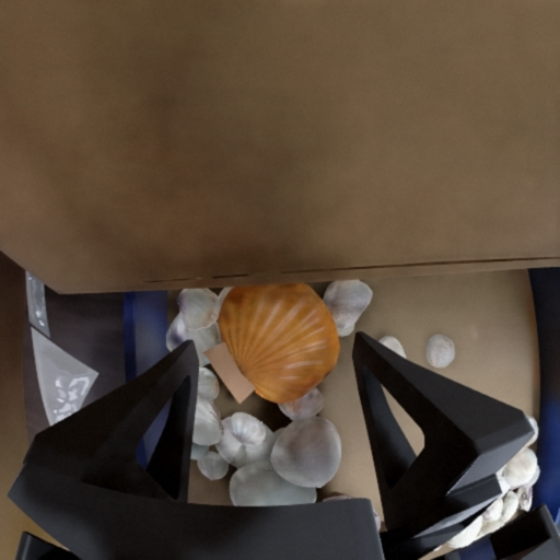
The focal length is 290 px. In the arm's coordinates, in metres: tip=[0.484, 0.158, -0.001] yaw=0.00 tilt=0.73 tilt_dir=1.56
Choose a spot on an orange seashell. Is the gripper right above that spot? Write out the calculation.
Orange seashell: at (278, 364)
Going straight down, the gripper lands at: (274, 348)
Offset right in the image ≈ 0.001 m
Offset up in the image ≈ -0.008 m
Image right, in the arm's axes = (cos(yaw), sin(yaw)) = (cos(0.00), sin(0.00)) = (1.000, 0.000)
Image up, in the arm's axes = (-sin(yaw), cos(yaw)) = (0.000, 1.000)
Move = offset right · image right + offset up · image up = 0.001 · (1.000, 0.000) + (-0.008) · (0.000, 1.000) = (0.001, -0.008) m
Goal = tip + move = (0.484, 0.158) + (0.001, -0.008) = (0.485, 0.150) m
Distance to move = √(0.001² + (-0.008)²) = 0.008 m
Lined up (within 0.02 m)? 0.008 < 0.02, so yes
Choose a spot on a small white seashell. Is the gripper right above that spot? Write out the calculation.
Small white seashell: at (443, 351)
Going straight down, the gripper lands at: (274, 348)
Offset right in the image ≈ 0.095 m
Offset up in the image ≈ -0.012 m
Image right, in the arm's axes = (cos(yaw), sin(yaw)) = (cos(0.00), sin(0.00)) = (1.000, 0.000)
Image up, in the arm's axes = (-sin(yaw), cos(yaw)) = (0.000, 1.000)
Move = offset right · image right + offset up · image up = 0.095 · (1.000, 0.000) + (-0.012) · (0.000, 1.000) = (0.095, -0.012) m
Goal = tip + move = (0.484, 0.158) + (0.095, -0.012) = (0.579, 0.146) m
Distance to move = √(0.095² + (-0.012)²) = 0.096 m
Lined up (within 0.02 m)? 0.096 ≥ 0.02, so no
